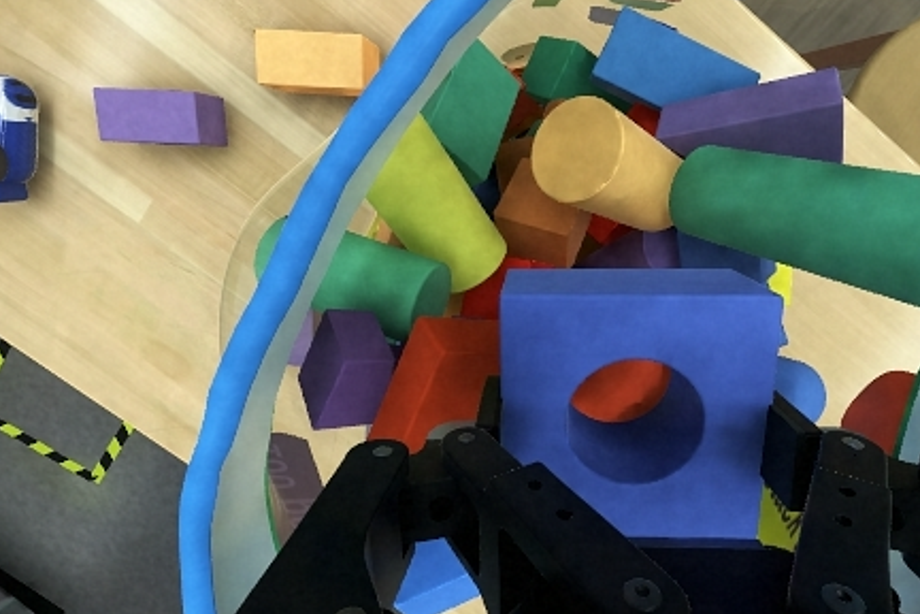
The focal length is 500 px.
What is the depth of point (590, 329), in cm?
13.3
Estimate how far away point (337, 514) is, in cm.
8.9
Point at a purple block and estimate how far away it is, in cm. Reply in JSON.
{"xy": [341, 363], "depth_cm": 16.5}
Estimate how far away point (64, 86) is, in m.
0.394
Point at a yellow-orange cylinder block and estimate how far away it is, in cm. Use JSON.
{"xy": [599, 165], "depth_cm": 17.5}
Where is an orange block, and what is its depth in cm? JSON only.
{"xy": [290, 69], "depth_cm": 34.5}
